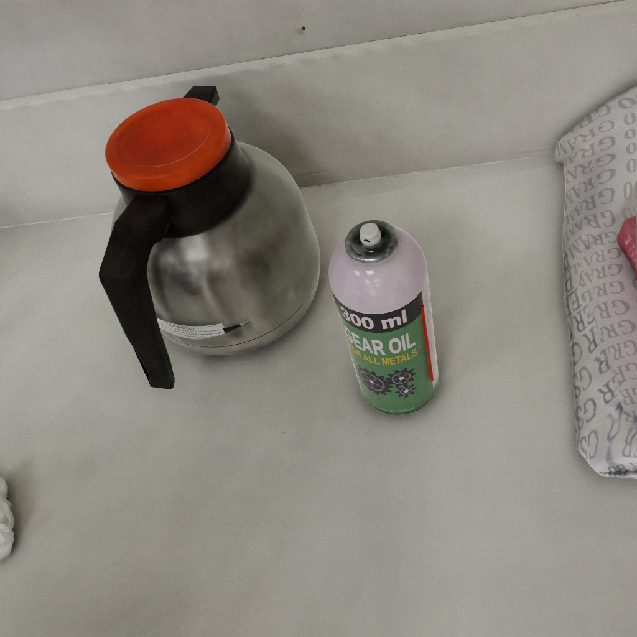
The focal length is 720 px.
Which of pixel [361, 104] and the spray can @ [399, 341] is at the front, depth-wise?
Answer:
spray can @ [399, 341]
Which of the steel coffee pot @ [220, 227] and pixel [28, 376] is at the front, depth-wise?
Answer:
steel coffee pot @ [220, 227]
Which of pixel [437, 494] and pixel [65, 40] is at the front, depth-wise?
Answer:
pixel [437, 494]
What is the direct line distance between the steel coffee pot @ [220, 227] and the spray can @ [399, 341] (centimeters)? Number only.
Answer:
16.2
